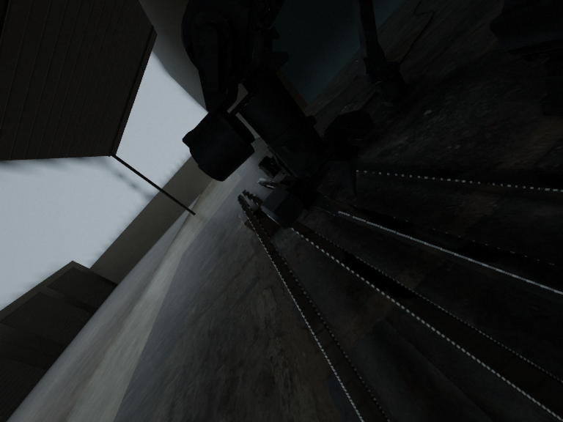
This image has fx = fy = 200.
the metal bar at x=510, y=267 depth value: 16.5 centimetres
depth at the surface at x=307, y=179: 26.4 centimetres
the surface at x=297, y=300 camera distance: 29.3 centimetres
estimated depth of the surface at x=407, y=289: 20.7 centimetres
